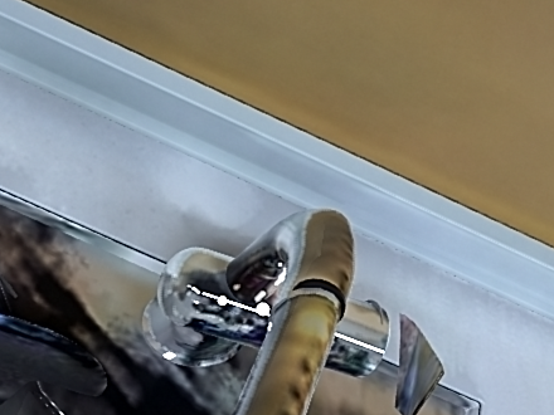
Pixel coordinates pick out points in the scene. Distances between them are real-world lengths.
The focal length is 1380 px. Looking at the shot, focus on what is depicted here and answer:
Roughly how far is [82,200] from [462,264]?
0.25 meters

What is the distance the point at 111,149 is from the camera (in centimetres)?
81.3

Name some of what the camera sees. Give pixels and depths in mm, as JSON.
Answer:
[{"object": "faucet", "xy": [297, 291], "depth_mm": 565}]

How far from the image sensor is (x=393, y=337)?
0.85 meters

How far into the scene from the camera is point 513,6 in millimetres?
715

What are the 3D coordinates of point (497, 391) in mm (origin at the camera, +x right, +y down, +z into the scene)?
(137, 115, 865)

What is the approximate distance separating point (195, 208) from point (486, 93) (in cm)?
18.3

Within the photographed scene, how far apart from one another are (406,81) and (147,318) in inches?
7.85

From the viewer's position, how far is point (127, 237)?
31.19 inches

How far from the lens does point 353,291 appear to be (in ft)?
2.78

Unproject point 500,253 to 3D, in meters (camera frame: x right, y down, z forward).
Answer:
(0.139, 0.029, 0.864)

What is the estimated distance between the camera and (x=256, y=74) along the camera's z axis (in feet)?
2.63

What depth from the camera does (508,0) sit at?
0.71m

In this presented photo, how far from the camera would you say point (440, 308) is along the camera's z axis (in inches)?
34.36
